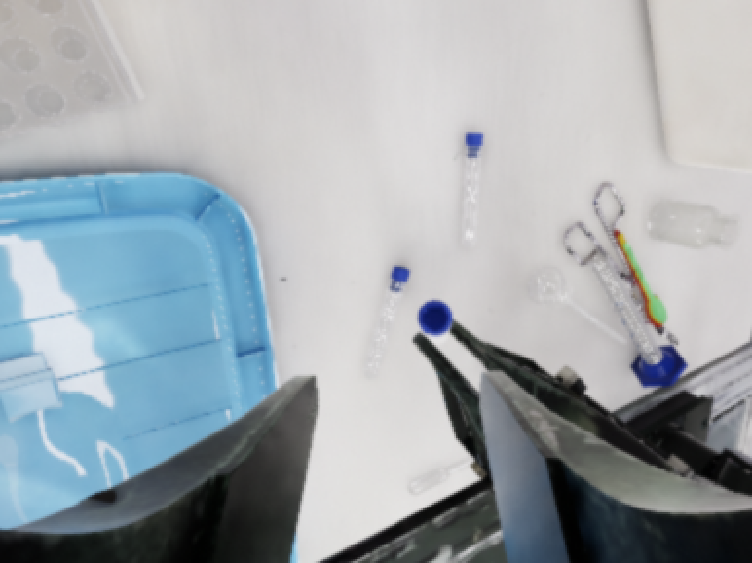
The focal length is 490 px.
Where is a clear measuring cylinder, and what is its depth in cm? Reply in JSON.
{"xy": [667, 361], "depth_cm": 52.4}
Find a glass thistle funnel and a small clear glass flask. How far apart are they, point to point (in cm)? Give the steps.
Glass thistle funnel: at (546, 293), depth ≈ 44.9 cm
Small clear glass flask: at (694, 225), depth ≈ 46.2 cm
Difference across the image ≈ 15.6 cm
Depth difference = 46.2 - 44.9 = 1.3 cm
Straight-line distance = √(difference across the image² + depth difference²) = √(15.6² + 1.3²) = 15.7 cm
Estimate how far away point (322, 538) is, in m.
0.39
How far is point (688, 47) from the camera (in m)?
0.41
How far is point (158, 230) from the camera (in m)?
0.26
